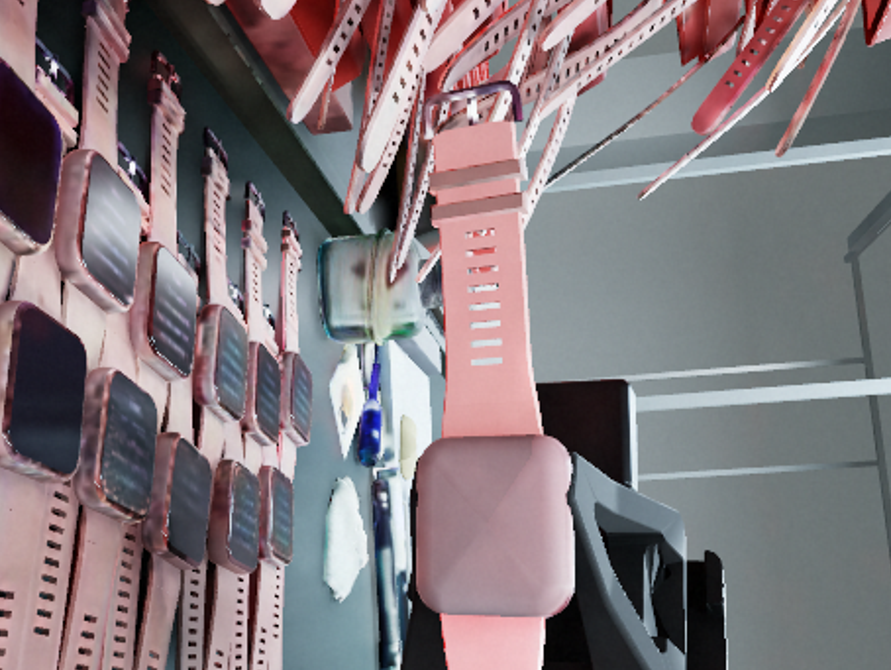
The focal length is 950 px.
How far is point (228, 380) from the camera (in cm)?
38.7
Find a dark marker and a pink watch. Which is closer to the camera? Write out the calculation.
Dark marker: at (389, 568), depth ≈ 68.6 cm
Pink watch: at (495, 505), depth ≈ 22.6 cm
Depths: 22.6 < 68.6
Closer: pink watch
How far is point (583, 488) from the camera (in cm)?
23.2
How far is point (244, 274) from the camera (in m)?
0.451
